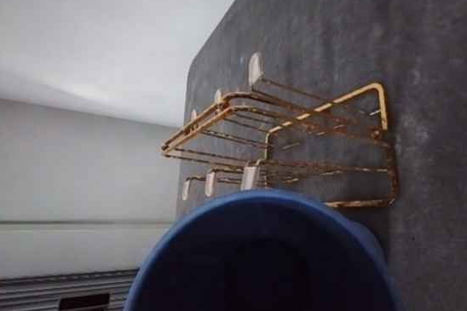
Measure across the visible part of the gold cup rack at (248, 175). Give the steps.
True size ≈ 18.9 cm
Edge pixels: (186, 124), (380, 133)
Size in the image = √((380 − 186)² + (133 − 124)²) = 194 px
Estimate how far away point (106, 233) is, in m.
1.364
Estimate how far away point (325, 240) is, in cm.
11.9
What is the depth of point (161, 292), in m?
0.102
